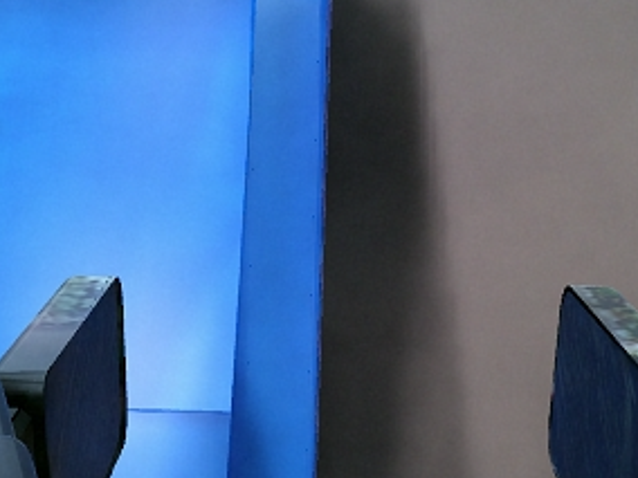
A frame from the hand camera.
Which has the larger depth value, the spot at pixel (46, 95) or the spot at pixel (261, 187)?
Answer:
the spot at pixel (46, 95)
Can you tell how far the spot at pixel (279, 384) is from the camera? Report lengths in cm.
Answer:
about 18.8 centimeters
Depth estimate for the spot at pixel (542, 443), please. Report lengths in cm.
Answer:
about 30.2 centimeters
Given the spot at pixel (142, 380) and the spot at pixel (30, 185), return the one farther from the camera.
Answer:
the spot at pixel (30, 185)
